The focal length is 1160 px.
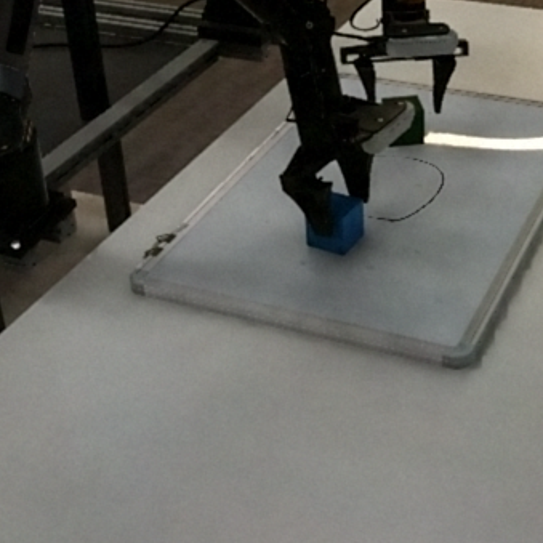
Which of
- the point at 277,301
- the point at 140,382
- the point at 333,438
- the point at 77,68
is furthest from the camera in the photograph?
the point at 77,68

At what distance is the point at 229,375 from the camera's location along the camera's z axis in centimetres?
117.2

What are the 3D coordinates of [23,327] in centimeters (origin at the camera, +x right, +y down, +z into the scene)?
(-26.7, 6.0, 126.4)

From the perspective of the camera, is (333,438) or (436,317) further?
(436,317)

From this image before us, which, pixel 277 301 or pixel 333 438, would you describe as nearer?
pixel 333 438

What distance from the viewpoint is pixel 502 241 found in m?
1.321

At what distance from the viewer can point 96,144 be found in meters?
1.540

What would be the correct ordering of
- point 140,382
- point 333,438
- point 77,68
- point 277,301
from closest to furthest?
point 333,438, point 140,382, point 277,301, point 77,68

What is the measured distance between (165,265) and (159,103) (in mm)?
404

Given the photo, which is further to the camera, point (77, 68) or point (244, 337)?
point (77, 68)

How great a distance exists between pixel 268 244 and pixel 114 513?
421 millimetres

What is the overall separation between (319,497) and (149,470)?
160 mm

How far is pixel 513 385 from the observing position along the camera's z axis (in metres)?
1.130

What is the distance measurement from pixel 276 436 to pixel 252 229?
13.65 inches

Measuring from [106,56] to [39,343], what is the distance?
2.253 feet

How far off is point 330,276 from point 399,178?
0.747 ft

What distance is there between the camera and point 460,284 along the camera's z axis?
1253 millimetres

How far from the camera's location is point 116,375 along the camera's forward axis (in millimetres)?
1184

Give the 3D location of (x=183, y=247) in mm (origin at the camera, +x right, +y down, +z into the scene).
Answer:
(-102, -28, 1352)

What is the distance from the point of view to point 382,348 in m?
1.183

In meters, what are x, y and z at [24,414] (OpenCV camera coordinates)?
(-0.239, 0.138, 1.143)

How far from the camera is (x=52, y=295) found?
4.303ft

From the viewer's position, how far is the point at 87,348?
1.225m
